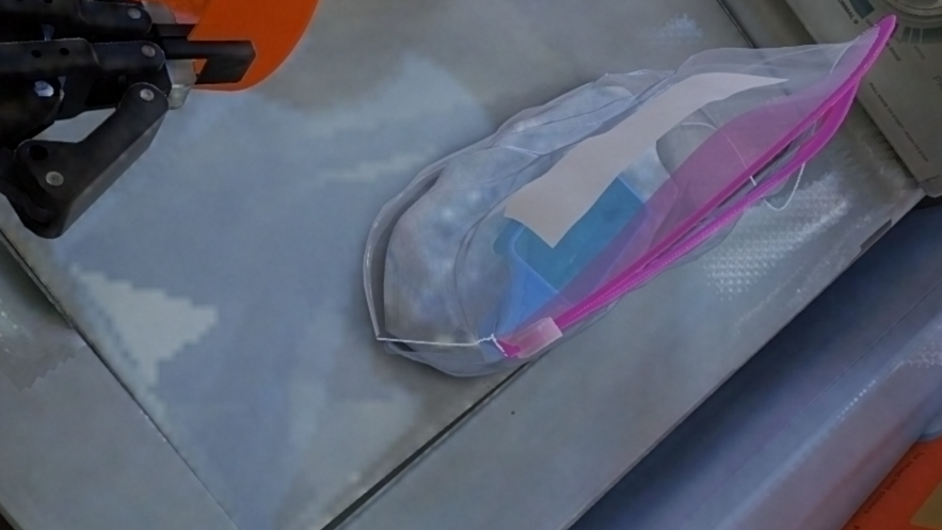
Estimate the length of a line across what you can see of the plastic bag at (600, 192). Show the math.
Real size ~ 30.4 cm
Edges: (373, 325), (894, 21)
Size in the image = sqrt((894 - 373)**2 + (325 - 21)**2) = 603 px
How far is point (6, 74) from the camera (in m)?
0.289
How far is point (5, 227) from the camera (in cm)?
48.3
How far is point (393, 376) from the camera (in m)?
0.521
